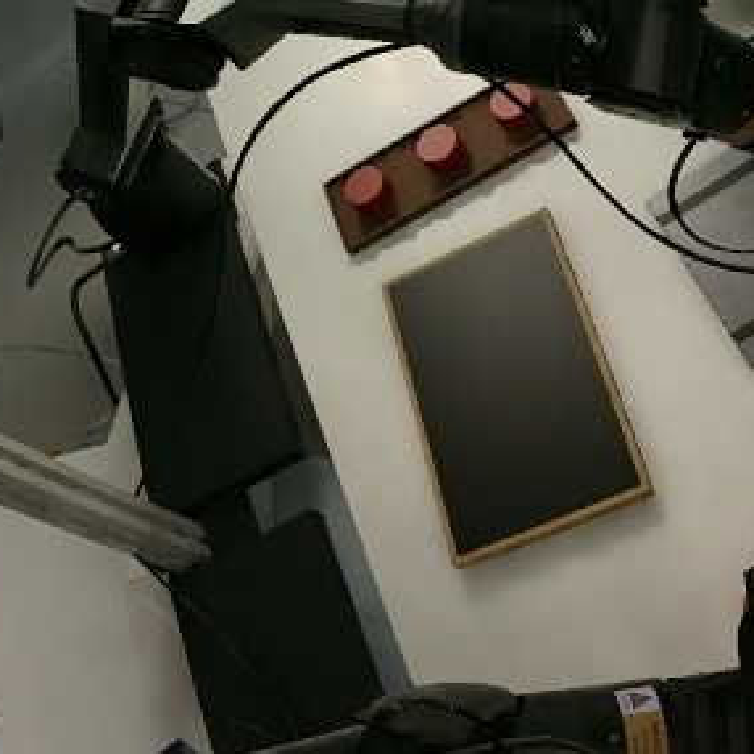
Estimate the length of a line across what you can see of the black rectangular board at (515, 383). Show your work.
True size ≈ 13.9 cm
Opposite edges: (416, 420), (603, 352)
Apparent size = √((603 - 416)² + (420 - 352)²) = 199 px
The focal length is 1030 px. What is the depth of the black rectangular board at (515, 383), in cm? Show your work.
Depth = focal length · true size / apparent size = 1030 · 13.9 / 199 = 71.9 cm
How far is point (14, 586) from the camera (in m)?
0.86
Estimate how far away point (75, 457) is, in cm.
88.8
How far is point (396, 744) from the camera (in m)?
0.36
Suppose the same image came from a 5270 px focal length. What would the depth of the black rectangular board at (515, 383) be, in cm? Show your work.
Depth = focal length · true size / apparent size = 5270 · 13.9 / 199 = 368.1 cm
